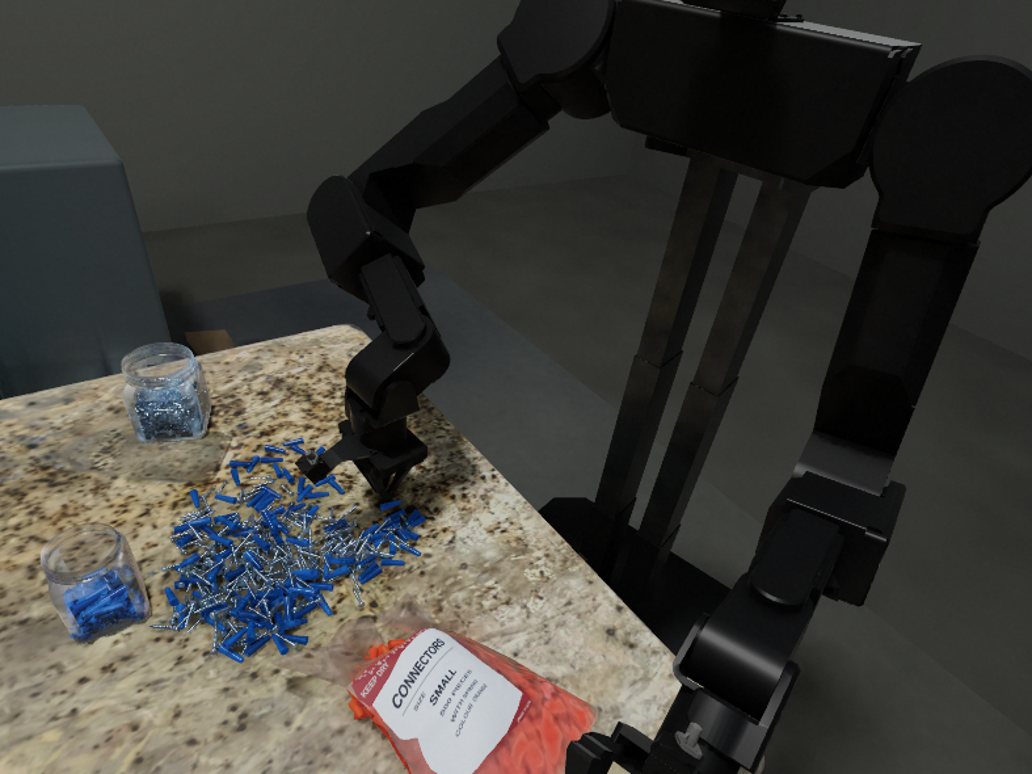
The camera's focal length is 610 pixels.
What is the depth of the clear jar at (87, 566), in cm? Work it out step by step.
Physical size ≈ 11.6 cm
Edges: (72, 526), (113, 632)
Size in pixels = √((113 − 72)² + (632 − 526)²) = 114 px
Depth = focal length × physical size / size in pixels = 610 × 11.6 / 114 = 62.1 cm
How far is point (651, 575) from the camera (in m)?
1.114
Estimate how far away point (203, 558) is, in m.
0.713
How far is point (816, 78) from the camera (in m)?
0.525
